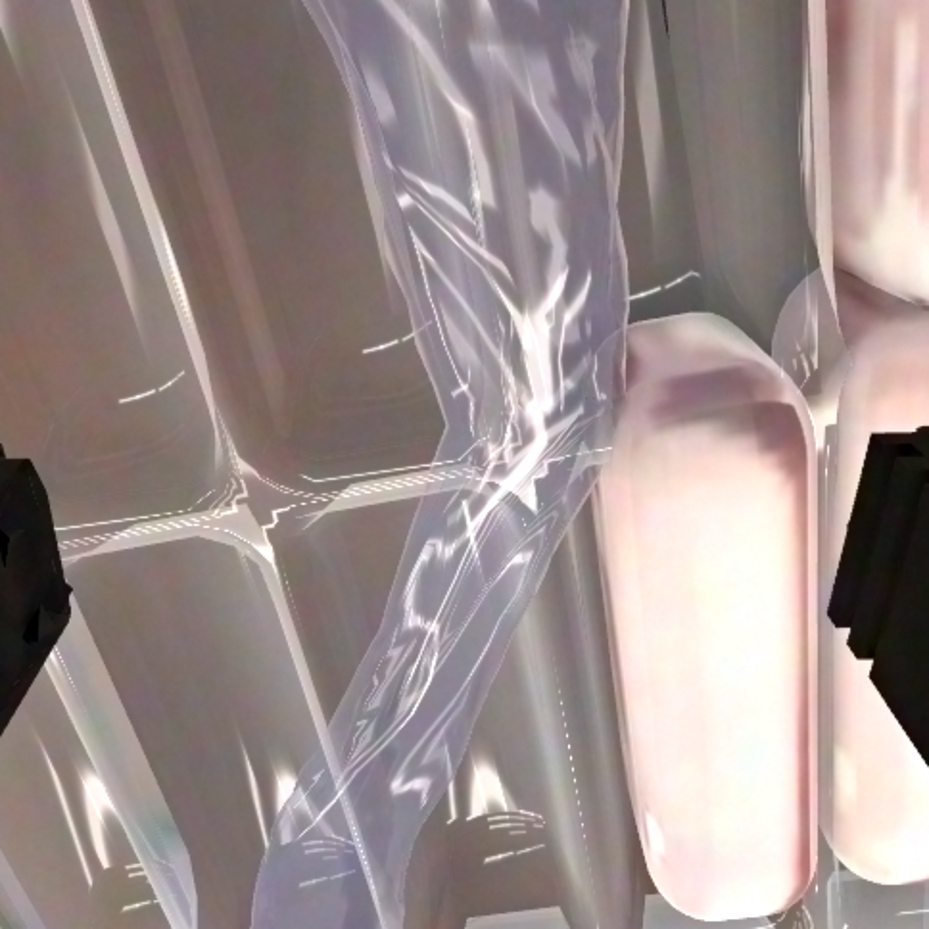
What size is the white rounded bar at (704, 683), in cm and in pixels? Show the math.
True span: about 10.4 cm
Edges: (701, 317), (707, 921)
Span in pixels = sqrt((707 - 701)^2 + (921 - 317)^2) = 604 px
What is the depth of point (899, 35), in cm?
10.3
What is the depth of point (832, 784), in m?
0.154
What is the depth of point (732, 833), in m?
0.150
